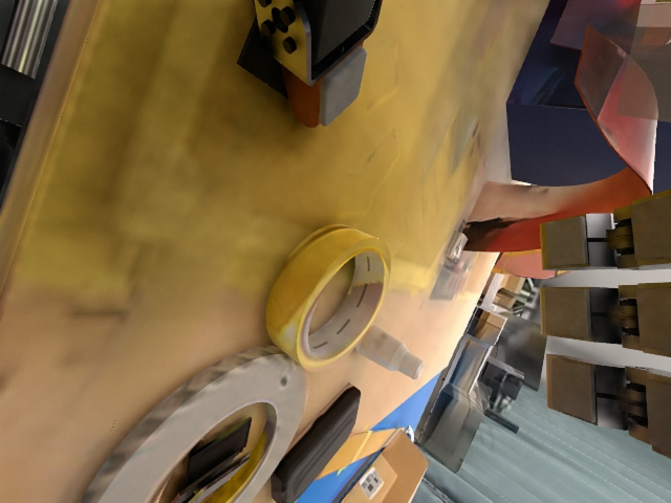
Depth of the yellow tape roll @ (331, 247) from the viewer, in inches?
6.4 inches.

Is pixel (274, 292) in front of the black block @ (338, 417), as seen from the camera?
Yes.

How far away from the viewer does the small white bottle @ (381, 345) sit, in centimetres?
27.5 centimetres.

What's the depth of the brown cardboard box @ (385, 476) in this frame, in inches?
22.8 inches.

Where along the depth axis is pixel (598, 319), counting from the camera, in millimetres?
158 millimetres.

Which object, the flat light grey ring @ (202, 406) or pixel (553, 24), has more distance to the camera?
Pixel (553, 24).

